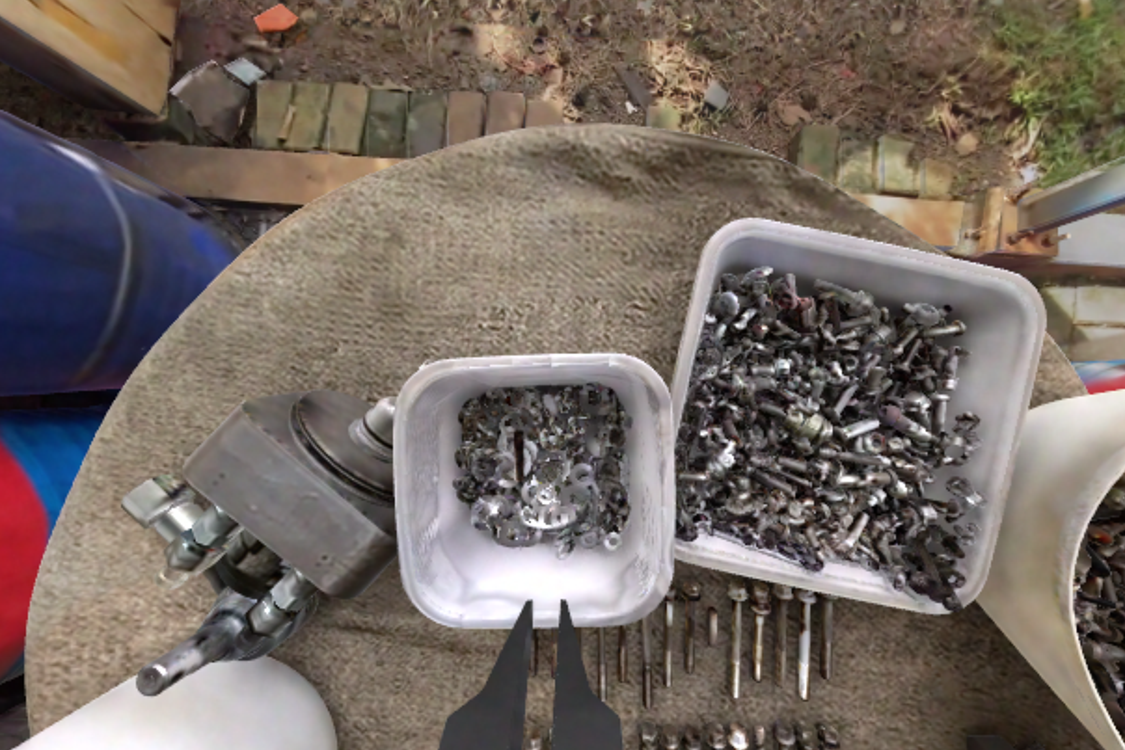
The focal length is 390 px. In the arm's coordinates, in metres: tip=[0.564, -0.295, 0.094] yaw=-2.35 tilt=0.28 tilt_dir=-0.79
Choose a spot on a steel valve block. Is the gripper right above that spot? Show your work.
Steel valve block: pixel (297, 503)
Spot straight below the gripper: (559, 511)
Gap right in the image ≈ -0.091 m
Gap up in the image ≈ 0.020 m
Image right, in the arm's axes = (cos(yaw), sin(yaw)) = (cos(-2.35), sin(-2.35)) = (-0.703, -0.711)
Image up, in the arm's axes = (-sin(yaw), cos(yaw)) = (0.711, -0.703)
Move = gap right × image right + gap up × image up = -0.091 × (-0.703, -0.711) + 0.020 × (0.711, -0.703) = (0.078, 0.051) m
Target = tip + move = (0.564, -0.295) + (0.078, 0.051) = (0.642, -0.244) m
Distance to move = √(0.078² + 0.051²) = 0.093 m
Lined up (within 0.02 m)? 0.093 ≥ 0.02, so no
